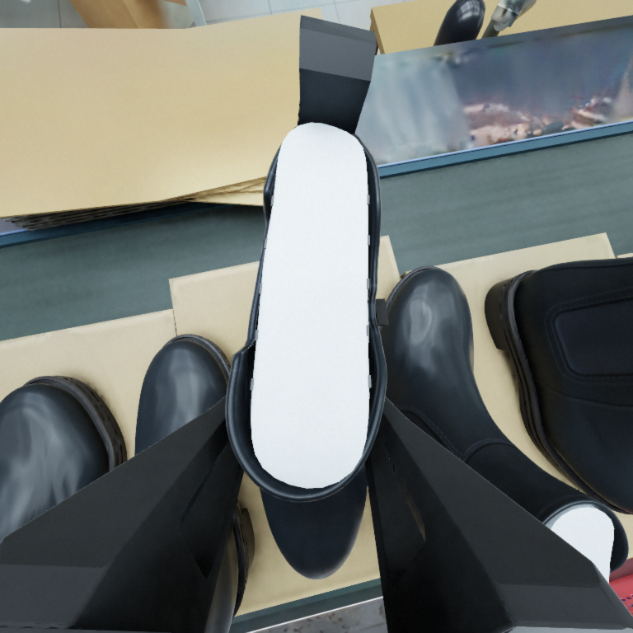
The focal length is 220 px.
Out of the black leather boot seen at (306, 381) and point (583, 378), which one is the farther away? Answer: point (583, 378)
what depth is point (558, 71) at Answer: about 43.3 cm
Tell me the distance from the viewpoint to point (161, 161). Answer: about 31.4 cm
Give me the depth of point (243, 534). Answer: about 20.2 cm
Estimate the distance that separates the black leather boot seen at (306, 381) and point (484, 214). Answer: about 50.7 cm
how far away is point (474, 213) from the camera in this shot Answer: about 40.7 cm
